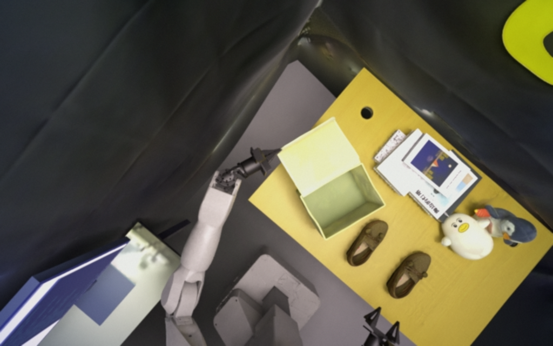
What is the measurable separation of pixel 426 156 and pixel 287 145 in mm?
587

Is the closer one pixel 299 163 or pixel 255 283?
pixel 299 163

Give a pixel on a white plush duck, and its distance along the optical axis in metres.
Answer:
[467,245], 1.035 metres

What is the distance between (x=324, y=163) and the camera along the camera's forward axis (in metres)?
0.95

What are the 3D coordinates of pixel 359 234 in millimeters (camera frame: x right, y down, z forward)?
(365, 272, 1119)

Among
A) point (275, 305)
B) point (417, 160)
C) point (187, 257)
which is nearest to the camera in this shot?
point (187, 257)

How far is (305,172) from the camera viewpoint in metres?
0.94

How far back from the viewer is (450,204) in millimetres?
1065

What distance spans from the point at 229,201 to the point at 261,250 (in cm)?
98.9

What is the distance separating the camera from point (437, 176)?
1037 millimetres

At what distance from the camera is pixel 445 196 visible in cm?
104.5

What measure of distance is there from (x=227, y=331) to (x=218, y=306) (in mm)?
189

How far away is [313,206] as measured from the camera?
111.7cm

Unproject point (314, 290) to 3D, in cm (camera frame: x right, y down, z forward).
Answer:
(25.4, 78.0, 169.7)

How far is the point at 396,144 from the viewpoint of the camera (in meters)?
1.10

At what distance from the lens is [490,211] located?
1.02 m

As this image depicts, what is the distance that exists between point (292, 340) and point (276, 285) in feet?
1.59

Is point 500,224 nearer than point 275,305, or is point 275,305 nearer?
point 500,224

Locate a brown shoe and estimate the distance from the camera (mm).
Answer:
[399, 290], 1100 mm

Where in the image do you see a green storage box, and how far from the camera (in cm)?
[324,170], 94.5 cm

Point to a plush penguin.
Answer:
(498,219)

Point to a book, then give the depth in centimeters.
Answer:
(424, 163), 103.6 centimeters
